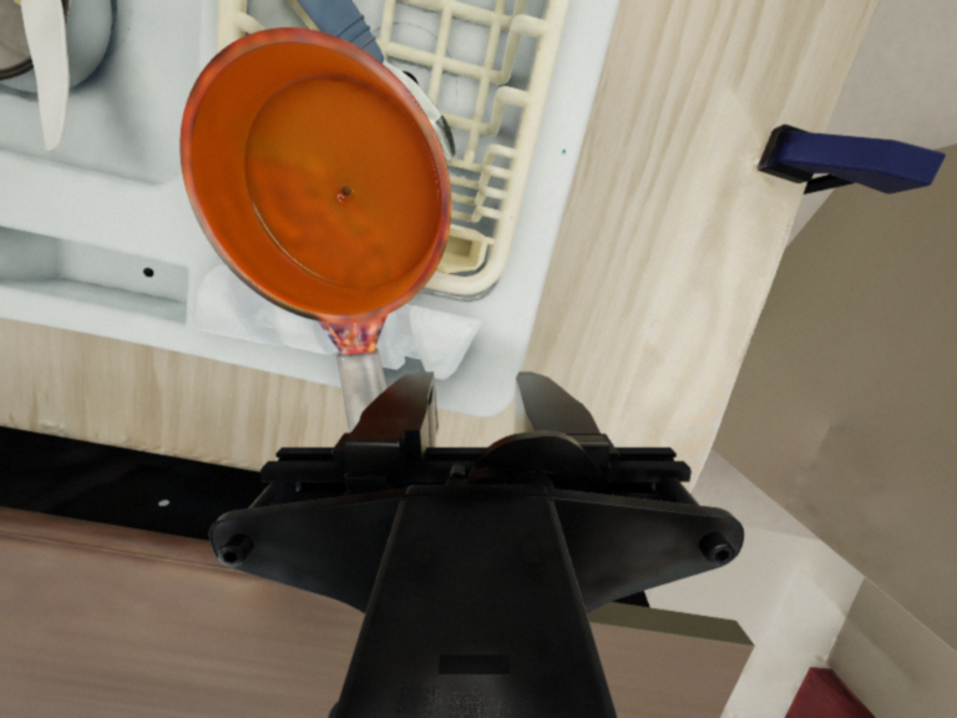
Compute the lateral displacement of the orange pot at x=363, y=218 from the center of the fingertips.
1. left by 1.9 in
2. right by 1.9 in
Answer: 1
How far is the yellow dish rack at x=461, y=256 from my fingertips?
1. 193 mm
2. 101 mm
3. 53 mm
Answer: 2
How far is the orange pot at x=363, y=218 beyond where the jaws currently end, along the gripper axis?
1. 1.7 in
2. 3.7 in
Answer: 1
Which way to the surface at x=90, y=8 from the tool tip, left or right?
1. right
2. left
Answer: 2
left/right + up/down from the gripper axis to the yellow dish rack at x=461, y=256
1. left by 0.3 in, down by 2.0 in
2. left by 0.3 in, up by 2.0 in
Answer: 2
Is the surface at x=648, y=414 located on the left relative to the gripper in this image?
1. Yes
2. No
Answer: 2
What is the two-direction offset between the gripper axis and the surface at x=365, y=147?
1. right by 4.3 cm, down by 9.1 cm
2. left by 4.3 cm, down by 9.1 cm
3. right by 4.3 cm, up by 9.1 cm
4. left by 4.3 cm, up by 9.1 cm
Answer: 4
